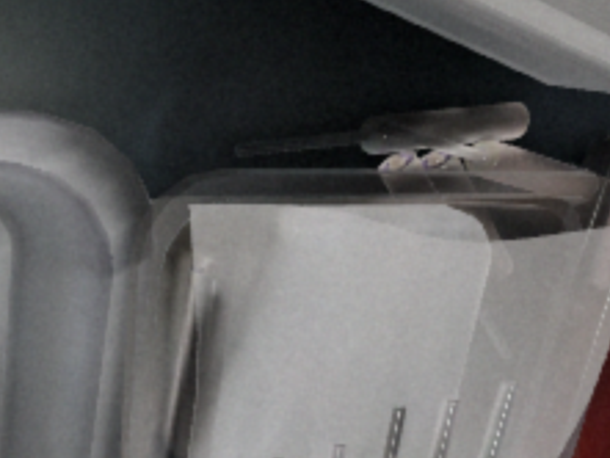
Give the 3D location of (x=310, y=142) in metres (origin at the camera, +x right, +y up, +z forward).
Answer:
(-0.002, 0.023, 0.175)

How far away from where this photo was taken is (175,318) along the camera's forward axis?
131 mm

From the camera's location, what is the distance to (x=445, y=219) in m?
0.169

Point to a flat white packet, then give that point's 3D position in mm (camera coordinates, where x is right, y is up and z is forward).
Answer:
(481,315), at (33, -20, 145)

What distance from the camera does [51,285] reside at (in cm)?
12.7

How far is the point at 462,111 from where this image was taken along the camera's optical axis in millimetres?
198

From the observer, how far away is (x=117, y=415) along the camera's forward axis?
0.117 meters

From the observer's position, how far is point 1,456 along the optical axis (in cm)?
14.8

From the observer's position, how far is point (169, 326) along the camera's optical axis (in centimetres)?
13.2

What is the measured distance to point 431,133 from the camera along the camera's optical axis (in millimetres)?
191
